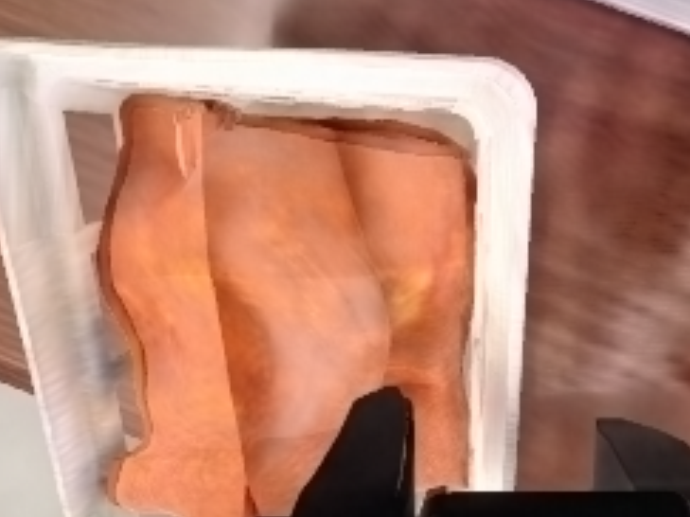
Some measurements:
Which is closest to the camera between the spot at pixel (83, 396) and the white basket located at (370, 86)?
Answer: white basket located at (370, 86)
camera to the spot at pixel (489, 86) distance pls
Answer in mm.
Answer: 123
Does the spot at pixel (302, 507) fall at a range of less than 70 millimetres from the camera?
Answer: no
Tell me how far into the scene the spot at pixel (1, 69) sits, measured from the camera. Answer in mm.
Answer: 149
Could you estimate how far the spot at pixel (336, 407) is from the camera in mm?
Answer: 175
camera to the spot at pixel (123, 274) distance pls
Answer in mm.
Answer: 171
